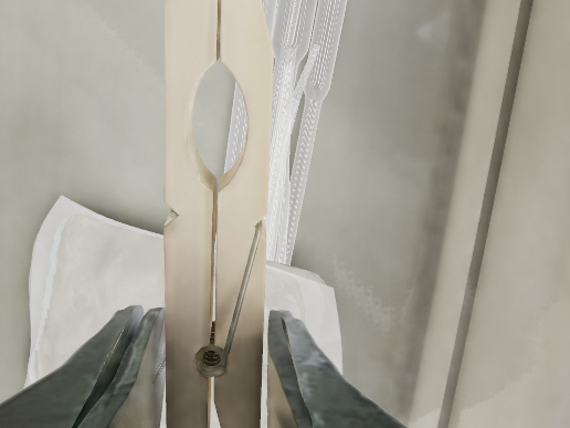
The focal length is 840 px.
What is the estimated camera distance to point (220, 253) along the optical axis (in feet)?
0.434

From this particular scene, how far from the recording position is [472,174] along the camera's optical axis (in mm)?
265

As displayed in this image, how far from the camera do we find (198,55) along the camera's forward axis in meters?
0.125

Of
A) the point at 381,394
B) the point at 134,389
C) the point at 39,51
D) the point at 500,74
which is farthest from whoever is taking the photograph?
the point at 381,394

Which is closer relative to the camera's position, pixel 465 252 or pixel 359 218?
pixel 465 252

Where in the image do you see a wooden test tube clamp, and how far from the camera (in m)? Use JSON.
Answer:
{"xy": [240, 10], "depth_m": 0.124}

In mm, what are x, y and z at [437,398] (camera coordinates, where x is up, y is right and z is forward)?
(-59, 49, 273)

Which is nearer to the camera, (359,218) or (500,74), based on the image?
(500,74)

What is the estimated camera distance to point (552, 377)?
191 millimetres

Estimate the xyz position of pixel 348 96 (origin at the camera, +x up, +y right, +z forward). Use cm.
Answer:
(3.9, 2.1, 28.5)

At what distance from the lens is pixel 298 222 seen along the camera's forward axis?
29.7 cm

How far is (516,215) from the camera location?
22.9cm

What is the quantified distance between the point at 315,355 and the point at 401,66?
18.1 centimetres

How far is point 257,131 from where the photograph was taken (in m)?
0.128

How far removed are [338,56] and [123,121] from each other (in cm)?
7.6

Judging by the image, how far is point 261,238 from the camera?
0.132 metres

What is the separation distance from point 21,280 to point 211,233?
0.197 m

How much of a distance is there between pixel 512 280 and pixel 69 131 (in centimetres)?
15.7
